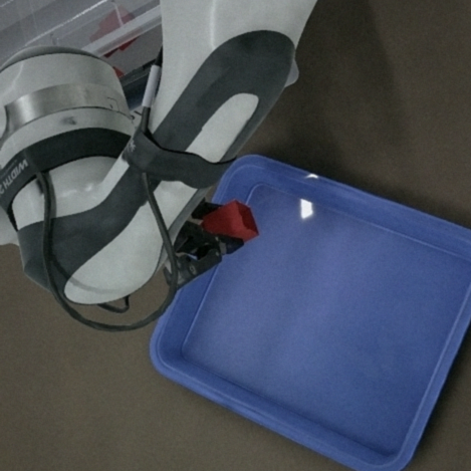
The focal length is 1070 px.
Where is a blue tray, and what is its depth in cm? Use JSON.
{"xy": [349, 344], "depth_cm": 113.8}
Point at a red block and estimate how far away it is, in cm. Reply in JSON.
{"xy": [232, 221], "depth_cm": 100.4}
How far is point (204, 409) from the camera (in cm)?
119.2
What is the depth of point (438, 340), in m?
1.10
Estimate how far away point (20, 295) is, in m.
1.32
